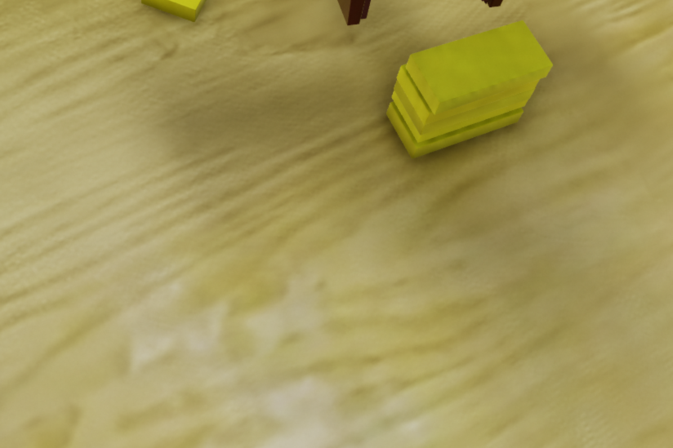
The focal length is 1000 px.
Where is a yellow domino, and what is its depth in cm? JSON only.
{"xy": [480, 60], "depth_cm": 32.9}
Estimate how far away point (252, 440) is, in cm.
28.5
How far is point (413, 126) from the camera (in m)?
0.341
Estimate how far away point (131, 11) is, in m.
0.353
